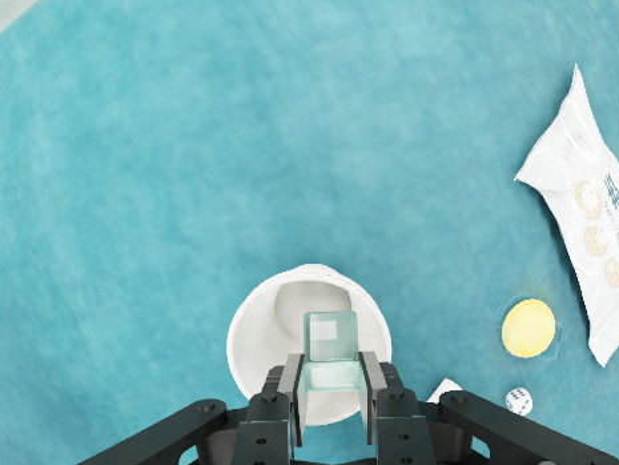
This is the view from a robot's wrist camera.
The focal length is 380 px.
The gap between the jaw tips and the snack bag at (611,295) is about 0.25 metres.
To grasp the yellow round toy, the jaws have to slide right.
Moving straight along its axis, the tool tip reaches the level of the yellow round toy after 0.10 metres.
